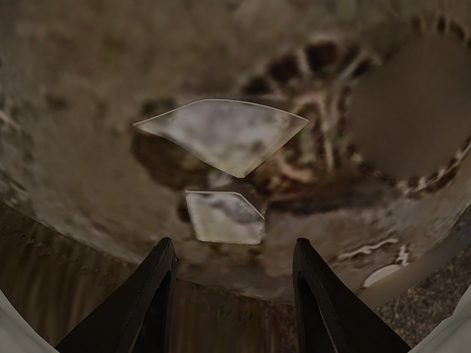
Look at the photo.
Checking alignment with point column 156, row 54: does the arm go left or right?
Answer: Left.
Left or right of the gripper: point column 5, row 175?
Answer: Left.
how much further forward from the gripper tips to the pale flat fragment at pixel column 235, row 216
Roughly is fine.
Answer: About 1 cm.
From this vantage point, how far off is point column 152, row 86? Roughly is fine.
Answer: About 7 cm.
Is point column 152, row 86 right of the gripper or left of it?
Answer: Left.
